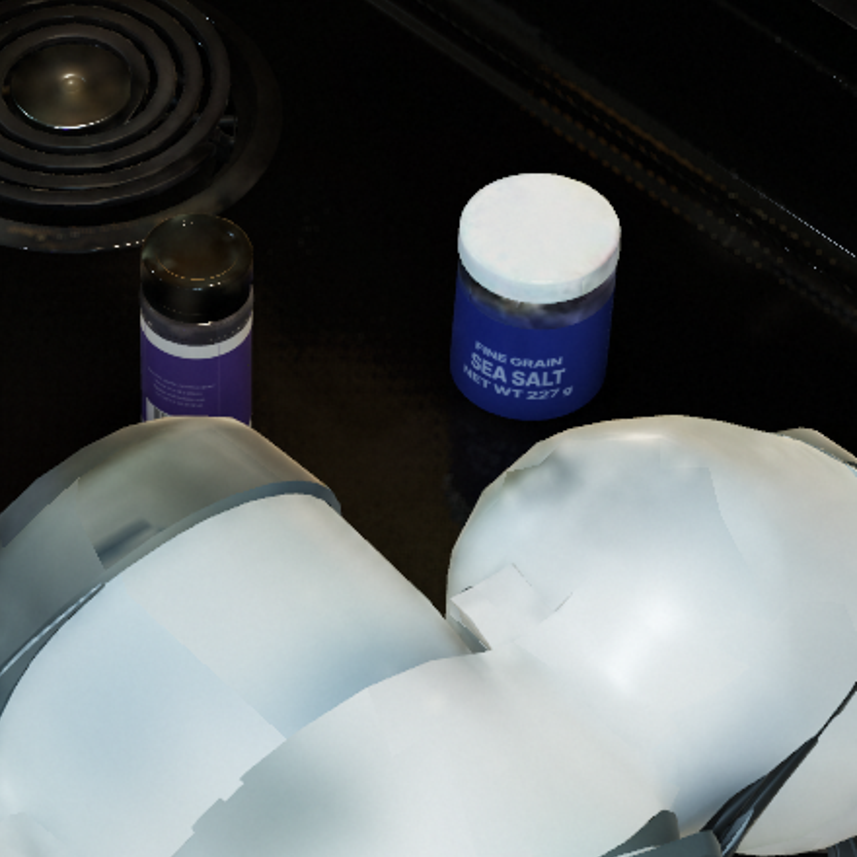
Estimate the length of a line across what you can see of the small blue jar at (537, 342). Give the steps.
Actual size ≈ 6.5 cm
Endpoints: (452, 337), (609, 347)
Size in the image = √((609 - 452)² + (347 - 337)²) = 157 px
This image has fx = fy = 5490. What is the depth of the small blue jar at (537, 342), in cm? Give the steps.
Distance = focal length × actual size / size in the image = 5490 × 6.5 / 157 = 227.3 cm
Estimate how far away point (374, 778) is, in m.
1.288
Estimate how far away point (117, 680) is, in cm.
131.4
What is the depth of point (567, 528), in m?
1.344
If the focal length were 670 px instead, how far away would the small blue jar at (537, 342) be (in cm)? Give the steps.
Distance = focal length × actual size / size in the image = 670 × 6.5 / 157 = 27.7 cm
